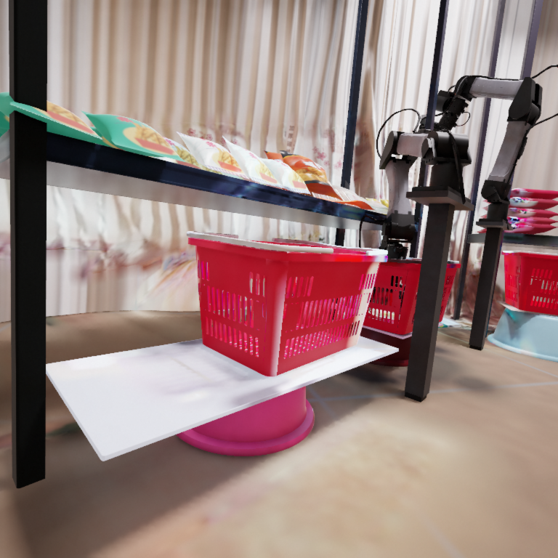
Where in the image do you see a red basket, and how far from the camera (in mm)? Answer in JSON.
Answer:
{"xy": [328, 266], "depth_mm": 557}

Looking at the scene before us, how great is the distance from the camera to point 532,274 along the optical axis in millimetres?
1393

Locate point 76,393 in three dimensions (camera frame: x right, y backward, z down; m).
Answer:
(-0.247, -0.412, 0.140)

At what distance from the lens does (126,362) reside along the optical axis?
0.517 meters

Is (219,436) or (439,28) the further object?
(439,28)

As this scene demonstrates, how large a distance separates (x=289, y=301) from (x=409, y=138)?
0.655 meters

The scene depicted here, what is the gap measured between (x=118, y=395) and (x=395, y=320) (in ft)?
2.335

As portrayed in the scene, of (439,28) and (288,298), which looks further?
(439,28)

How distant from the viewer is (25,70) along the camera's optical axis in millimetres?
375

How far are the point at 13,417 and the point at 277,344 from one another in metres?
0.351

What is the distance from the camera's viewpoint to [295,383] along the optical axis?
51.0 centimetres

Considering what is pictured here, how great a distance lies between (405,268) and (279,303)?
51.1 centimetres

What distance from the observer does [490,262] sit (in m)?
1.198

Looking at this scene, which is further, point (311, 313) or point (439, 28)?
point (439, 28)

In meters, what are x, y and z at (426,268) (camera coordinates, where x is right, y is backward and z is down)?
(0.327, -0.747, -0.023)

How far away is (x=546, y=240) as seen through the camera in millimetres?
1371

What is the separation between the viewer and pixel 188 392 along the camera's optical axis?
1.461 ft

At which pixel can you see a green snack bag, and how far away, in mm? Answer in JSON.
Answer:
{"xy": [123, 136], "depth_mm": 451}

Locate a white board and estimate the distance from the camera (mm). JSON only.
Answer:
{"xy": [104, 394], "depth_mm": 416}

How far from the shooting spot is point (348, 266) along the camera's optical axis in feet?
1.991
